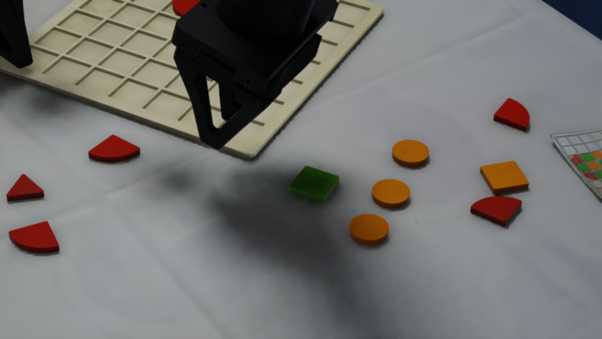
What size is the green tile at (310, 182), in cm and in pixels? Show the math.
Physical size: about 2.7 cm
Endpoints: (295, 178), (333, 190)
Apparent size = sqrt((333 - 295)^2 + (190 - 178)^2) = 40 px
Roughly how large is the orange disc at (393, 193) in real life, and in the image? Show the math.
Physical size: about 2.6 cm
Endpoints: (371, 193), (410, 193)
Apparent size = 410 - 371 = 39 px
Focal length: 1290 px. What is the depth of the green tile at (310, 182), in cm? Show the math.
Distance from the camera = focal length * physical size / apparent size = 1290 * 2.7 / 40 = 87.1 cm
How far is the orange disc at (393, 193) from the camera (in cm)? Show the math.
Distance from the camera = focal length * physical size / apparent size = 1290 * 2.6 / 39 = 86.0 cm
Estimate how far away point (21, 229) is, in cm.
81.6
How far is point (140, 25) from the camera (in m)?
1.005
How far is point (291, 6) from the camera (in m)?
0.745
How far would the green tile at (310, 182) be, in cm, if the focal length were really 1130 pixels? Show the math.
Distance from the camera = focal length * physical size / apparent size = 1130 * 2.7 / 40 = 76.3 cm
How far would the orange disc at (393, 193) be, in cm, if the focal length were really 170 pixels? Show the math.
Distance from the camera = focal length * physical size / apparent size = 170 * 2.6 / 39 = 11.3 cm
